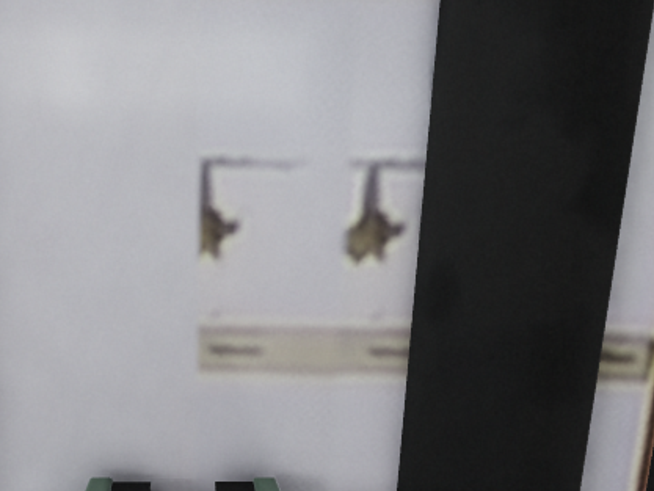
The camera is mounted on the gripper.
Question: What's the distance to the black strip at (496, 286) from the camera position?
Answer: 10.5 centimetres

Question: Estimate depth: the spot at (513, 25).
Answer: 9.5 centimetres

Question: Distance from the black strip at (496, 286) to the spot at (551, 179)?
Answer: 2.1 centimetres

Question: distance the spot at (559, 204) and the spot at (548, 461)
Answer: 5.1 centimetres

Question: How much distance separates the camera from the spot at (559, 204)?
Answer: 10.5 centimetres

